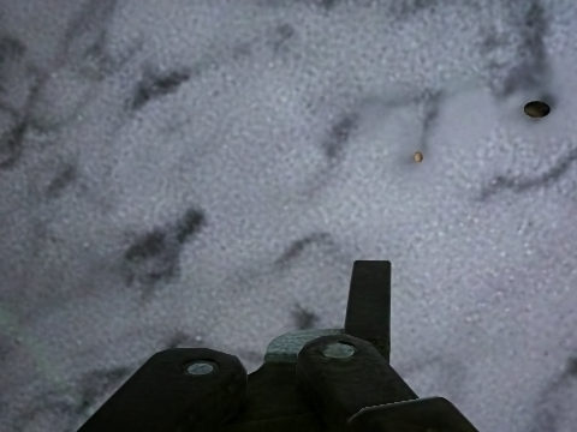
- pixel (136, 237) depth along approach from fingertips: 8.4 cm
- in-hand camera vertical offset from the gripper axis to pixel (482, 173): 0.4 cm up
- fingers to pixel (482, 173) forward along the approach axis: 8.5 cm
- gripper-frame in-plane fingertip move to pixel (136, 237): 10.1 cm left and 1.5 cm down
